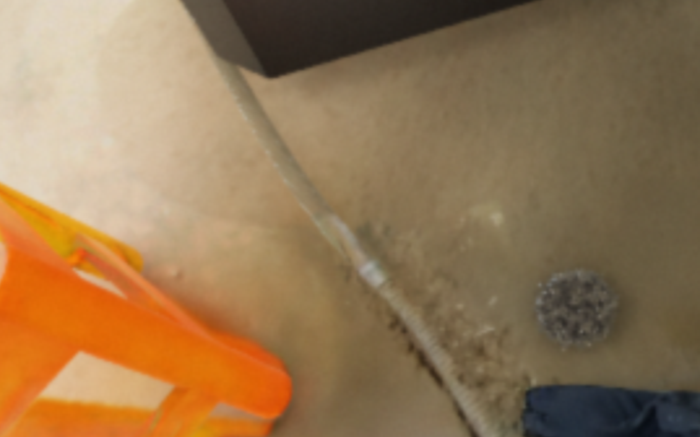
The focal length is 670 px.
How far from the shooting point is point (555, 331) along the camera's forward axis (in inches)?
22.13

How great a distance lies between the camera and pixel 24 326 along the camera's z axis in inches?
17.67

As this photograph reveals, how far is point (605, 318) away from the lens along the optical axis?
55.6cm

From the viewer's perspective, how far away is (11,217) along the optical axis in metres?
0.546

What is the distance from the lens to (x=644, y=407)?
49.9 centimetres

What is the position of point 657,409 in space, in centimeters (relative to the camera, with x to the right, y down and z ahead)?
(24.9, 15.4, 49.5)

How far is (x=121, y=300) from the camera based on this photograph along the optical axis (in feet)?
1.630

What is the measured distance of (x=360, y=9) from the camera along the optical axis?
0.748m

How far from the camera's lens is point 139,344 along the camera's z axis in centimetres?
49.7

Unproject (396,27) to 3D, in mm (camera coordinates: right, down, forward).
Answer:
(60, -203, 769)

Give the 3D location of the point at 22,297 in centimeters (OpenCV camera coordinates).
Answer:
(-19.1, 5.2, 43.6)

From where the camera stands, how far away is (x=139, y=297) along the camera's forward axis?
61.5cm
